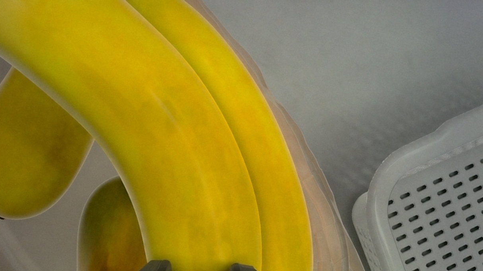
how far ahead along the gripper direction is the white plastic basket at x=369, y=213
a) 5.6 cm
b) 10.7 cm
b
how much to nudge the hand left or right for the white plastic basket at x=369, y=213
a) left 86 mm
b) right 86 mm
b
